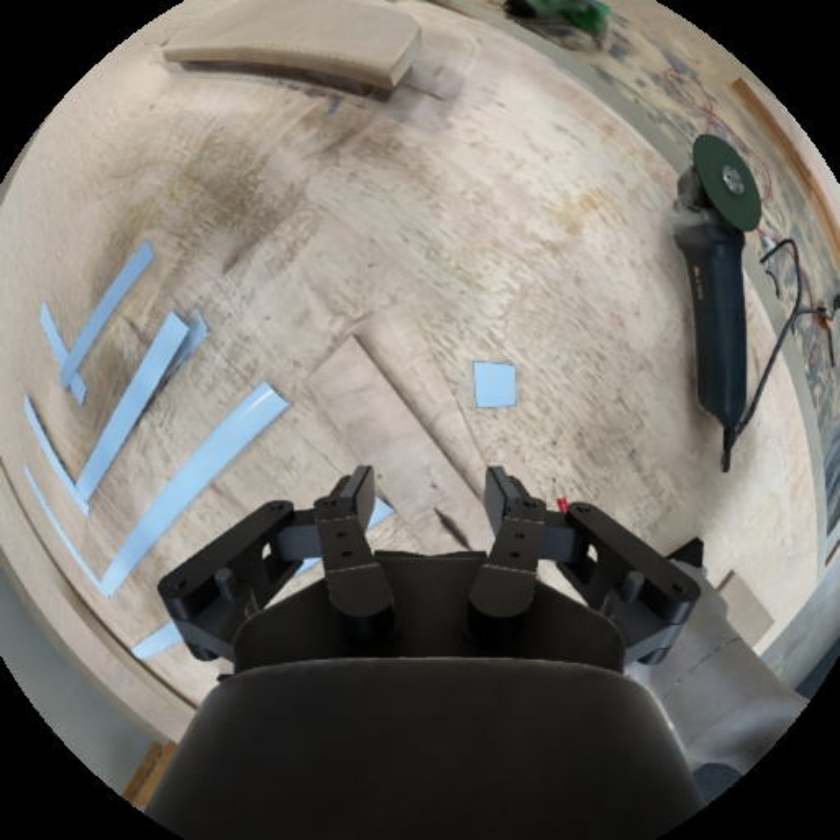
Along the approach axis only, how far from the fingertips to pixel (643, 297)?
14.2 cm
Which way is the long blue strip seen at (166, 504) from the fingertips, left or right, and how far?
left: 32.4 cm
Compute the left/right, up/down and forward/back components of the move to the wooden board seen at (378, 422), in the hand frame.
left: 4.3 cm; up: 0.2 cm; forward: 12.5 cm
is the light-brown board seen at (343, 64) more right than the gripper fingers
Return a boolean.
false
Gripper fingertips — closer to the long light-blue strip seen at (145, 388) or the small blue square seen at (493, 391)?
the small blue square
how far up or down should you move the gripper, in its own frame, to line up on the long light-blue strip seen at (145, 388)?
up: 3.7 cm
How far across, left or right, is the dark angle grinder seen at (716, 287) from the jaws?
right: 26.4 cm
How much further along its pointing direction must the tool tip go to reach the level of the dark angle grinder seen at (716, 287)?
8.7 cm
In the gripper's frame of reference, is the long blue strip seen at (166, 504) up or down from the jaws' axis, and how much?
down: 10.8 cm
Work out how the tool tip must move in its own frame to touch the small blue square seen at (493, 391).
right: 5.5 cm; up: 2.7 cm; forward: 13.9 cm
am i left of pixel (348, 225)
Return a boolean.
false
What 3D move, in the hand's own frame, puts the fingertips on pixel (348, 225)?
left: 7.3 cm; up: 17.8 cm; forward: 14.8 cm
